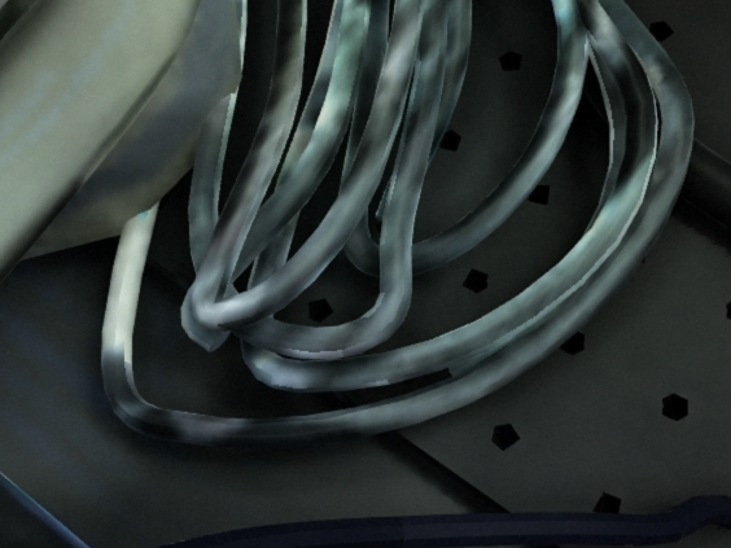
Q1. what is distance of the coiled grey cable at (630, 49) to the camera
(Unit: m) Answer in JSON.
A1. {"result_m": 0.237}

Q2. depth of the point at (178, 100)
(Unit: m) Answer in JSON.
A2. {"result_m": 0.239}

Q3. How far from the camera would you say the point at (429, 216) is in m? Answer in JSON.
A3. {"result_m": 0.259}

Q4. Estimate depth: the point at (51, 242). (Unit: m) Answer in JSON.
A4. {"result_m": 0.261}

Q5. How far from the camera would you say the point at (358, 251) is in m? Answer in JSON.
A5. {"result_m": 0.240}

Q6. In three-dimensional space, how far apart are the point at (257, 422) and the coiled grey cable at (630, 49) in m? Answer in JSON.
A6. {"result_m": 0.112}

